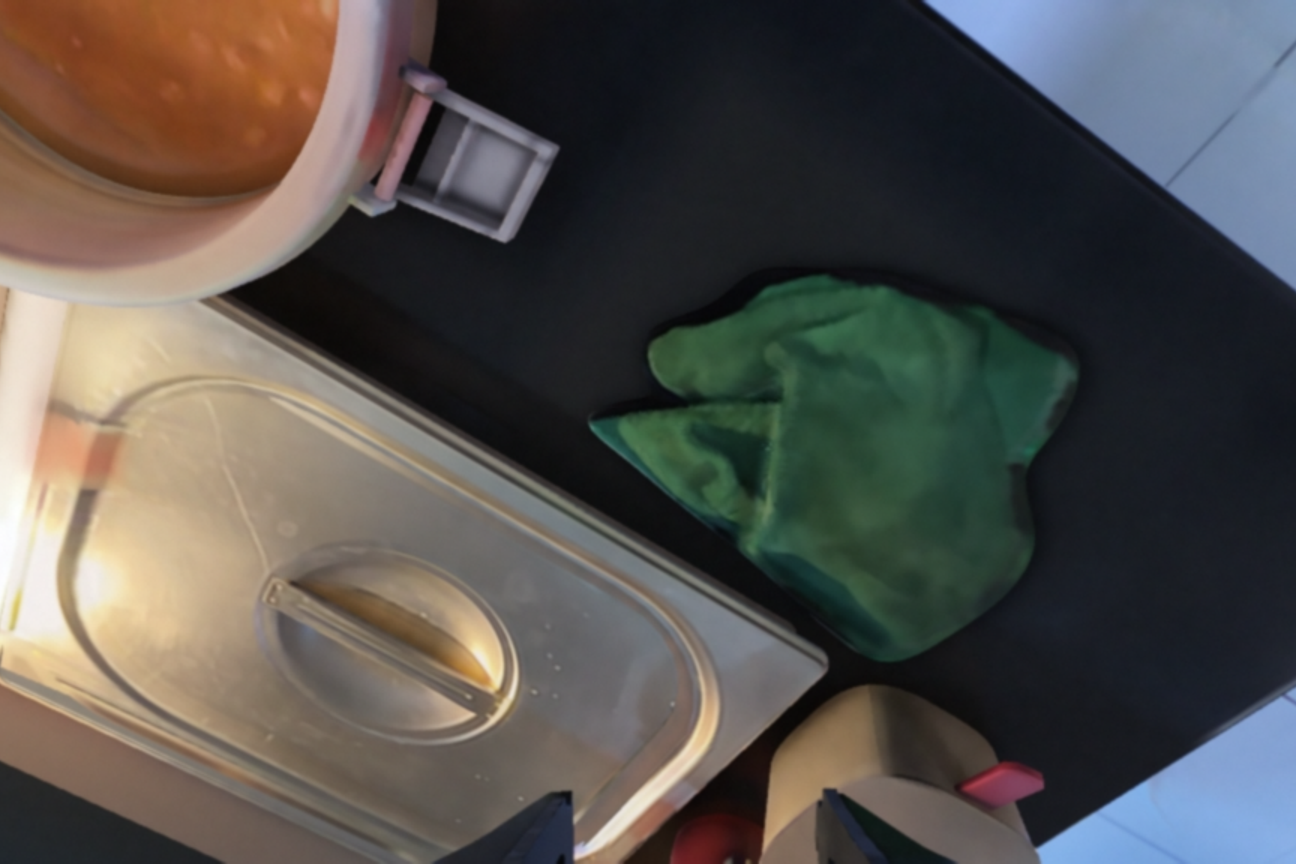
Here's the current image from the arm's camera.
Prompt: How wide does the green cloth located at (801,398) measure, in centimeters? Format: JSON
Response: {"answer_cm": 17.1}

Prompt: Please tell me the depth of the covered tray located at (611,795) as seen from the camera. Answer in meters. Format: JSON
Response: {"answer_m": 0.391}

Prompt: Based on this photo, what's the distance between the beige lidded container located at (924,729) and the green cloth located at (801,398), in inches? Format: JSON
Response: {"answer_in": 6.5}

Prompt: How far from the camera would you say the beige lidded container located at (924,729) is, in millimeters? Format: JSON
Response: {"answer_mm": 337}

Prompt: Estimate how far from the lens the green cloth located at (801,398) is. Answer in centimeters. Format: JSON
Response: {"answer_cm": 29.4}

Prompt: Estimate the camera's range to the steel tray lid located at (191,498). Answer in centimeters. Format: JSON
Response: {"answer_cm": 33.5}

